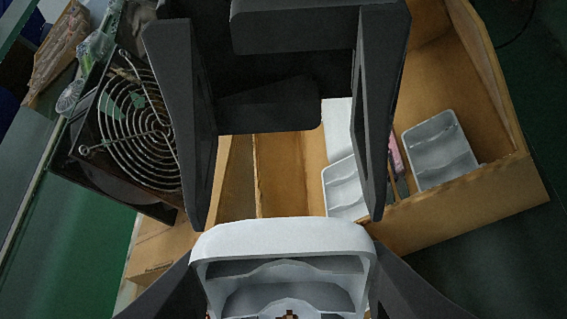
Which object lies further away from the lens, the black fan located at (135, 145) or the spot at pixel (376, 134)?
The black fan located at (135, 145).
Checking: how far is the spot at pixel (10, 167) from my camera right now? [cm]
109.4cm.
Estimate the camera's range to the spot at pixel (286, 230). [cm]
10.1cm.
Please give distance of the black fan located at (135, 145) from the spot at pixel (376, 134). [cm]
26.1cm.
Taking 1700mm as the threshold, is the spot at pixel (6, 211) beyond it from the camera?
No.
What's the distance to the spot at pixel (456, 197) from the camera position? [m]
0.249m.
